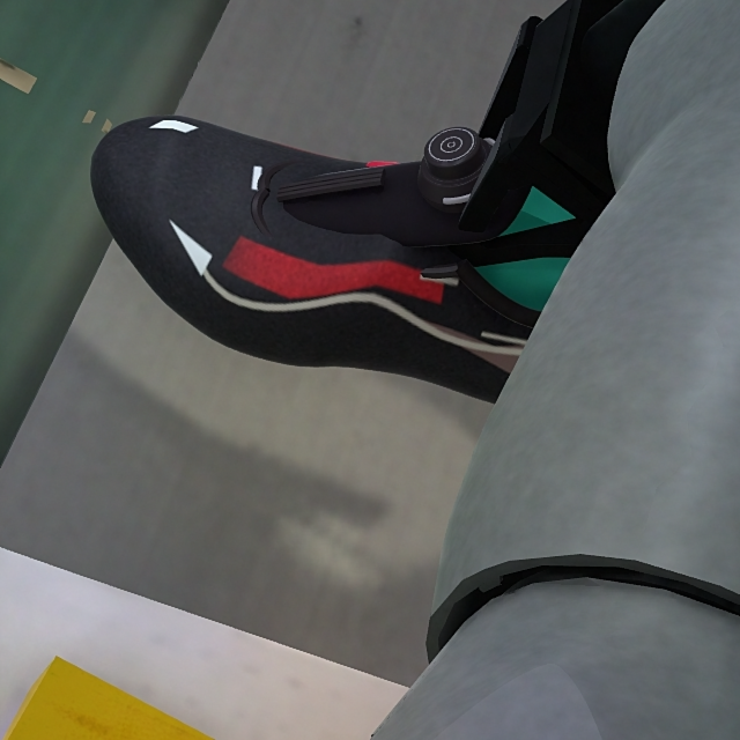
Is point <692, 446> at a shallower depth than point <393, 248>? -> Yep.
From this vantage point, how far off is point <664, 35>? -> Around 19.9 inches.
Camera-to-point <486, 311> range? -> Around 28.6 inches.
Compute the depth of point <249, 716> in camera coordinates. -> Around 27.1 inches.
